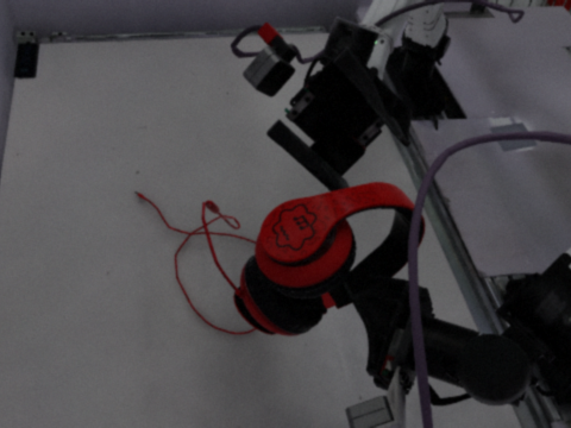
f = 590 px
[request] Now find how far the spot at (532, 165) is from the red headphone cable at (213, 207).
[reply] approximately 76.2 centimetres
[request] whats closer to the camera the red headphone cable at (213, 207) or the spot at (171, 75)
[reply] the red headphone cable at (213, 207)
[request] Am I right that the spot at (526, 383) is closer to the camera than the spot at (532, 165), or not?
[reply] yes
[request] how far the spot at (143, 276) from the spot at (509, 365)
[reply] approximately 58.3 centimetres
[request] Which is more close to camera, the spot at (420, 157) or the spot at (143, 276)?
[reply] the spot at (143, 276)
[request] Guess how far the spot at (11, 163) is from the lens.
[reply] approximately 101.7 centimetres
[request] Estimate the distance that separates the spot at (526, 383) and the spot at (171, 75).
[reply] approximately 95.3 centimetres
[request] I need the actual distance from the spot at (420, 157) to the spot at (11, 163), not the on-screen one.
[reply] approximately 74.3 centimetres
